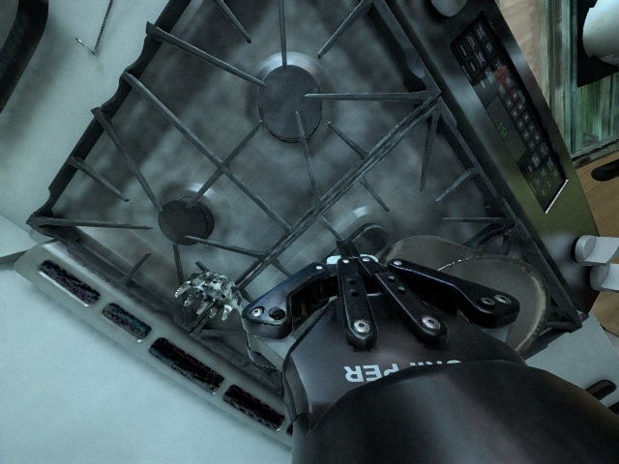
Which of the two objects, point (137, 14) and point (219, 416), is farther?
point (219, 416)

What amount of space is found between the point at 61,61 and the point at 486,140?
0.570m

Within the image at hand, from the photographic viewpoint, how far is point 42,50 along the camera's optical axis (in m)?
0.242

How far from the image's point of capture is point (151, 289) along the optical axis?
328mm

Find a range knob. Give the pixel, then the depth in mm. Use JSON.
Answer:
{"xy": [603, 249], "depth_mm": 302}

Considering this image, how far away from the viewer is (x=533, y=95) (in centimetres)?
27.7

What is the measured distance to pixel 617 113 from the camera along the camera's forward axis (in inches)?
16.06

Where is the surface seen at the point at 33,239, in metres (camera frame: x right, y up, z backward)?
(-0.433, -0.011, -0.296)

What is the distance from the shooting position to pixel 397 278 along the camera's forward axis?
0.312 ft

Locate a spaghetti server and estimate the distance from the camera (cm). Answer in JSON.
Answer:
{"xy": [228, 300], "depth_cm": 29.7}

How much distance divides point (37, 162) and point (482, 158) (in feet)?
2.141

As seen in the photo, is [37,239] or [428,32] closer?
[428,32]

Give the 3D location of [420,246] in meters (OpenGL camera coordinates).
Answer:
(0.138, -0.019, -0.234)

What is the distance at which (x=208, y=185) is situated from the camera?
0.252m

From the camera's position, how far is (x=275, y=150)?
12.00 inches

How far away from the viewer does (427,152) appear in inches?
9.74

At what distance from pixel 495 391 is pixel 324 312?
0.197ft

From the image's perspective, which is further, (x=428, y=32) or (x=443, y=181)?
(x=443, y=181)

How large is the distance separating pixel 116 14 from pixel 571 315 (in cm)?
83.3
